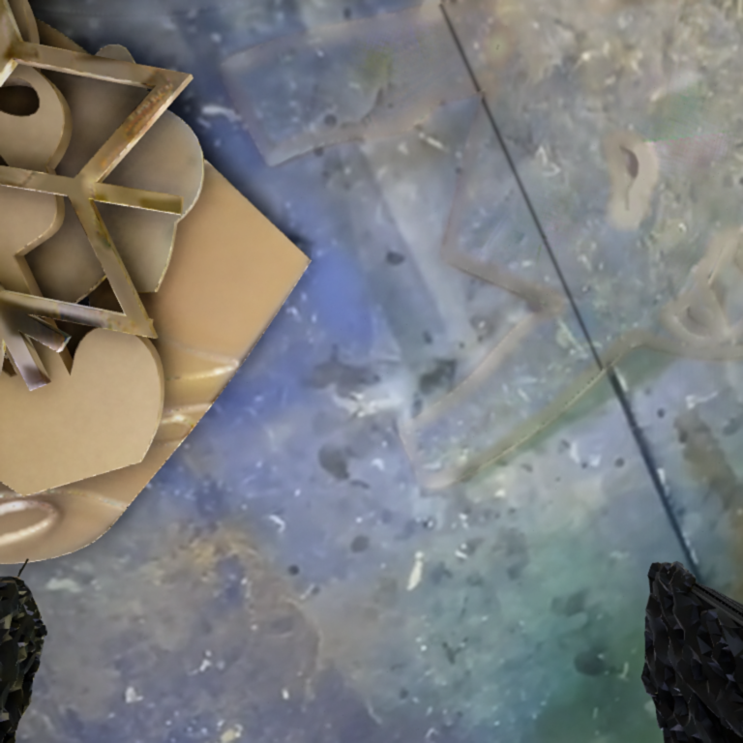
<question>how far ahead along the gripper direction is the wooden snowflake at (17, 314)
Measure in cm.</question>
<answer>11.6</answer>
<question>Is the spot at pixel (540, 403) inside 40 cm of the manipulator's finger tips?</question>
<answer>yes</answer>
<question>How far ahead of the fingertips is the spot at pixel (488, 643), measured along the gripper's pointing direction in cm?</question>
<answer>12.3</answer>
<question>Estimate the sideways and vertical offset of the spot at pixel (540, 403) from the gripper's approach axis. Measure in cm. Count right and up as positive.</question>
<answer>7.7, -4.4</answer>
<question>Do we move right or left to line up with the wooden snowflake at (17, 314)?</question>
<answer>left</answer>
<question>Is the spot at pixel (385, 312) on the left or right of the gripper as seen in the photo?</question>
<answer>right</answer>
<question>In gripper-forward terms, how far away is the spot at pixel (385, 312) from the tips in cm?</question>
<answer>15.3</answer>
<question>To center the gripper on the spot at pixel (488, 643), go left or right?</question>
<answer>right</answer>
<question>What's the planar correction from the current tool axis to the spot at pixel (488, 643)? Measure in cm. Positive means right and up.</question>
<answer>5.8, -14.3</answer>
